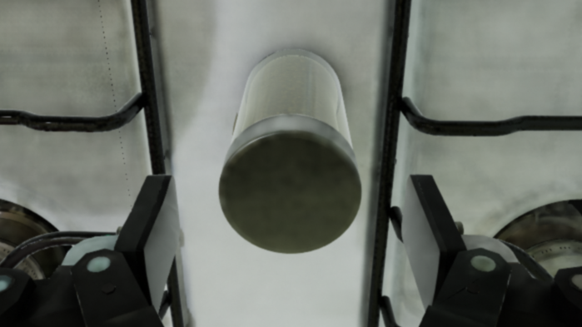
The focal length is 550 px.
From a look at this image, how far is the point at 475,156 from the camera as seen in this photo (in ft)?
0.959

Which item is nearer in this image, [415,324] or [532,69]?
[532,69]

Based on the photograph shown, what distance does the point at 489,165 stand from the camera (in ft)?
0.967

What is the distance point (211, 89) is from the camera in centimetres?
25.1

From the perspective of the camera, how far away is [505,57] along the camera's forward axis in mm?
268

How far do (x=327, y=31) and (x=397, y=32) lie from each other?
1.17 inches

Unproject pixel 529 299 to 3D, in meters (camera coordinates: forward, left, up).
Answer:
(0.115, -0.049, -0.028)

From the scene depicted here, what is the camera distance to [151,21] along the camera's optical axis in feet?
0.797

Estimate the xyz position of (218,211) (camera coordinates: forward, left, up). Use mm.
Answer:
(281, 37, -25)

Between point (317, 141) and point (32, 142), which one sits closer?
point (317, 141)

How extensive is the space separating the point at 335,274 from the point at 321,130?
15.1 centimetres

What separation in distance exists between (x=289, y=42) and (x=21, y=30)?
0.431 ft

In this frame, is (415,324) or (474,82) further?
(415,324)

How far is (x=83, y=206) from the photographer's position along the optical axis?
0.310m

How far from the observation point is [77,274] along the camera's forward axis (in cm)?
11.4

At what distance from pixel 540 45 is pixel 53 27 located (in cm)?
23.3

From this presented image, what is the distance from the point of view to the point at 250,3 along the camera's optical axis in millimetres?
234

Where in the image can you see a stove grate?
[32, 120]
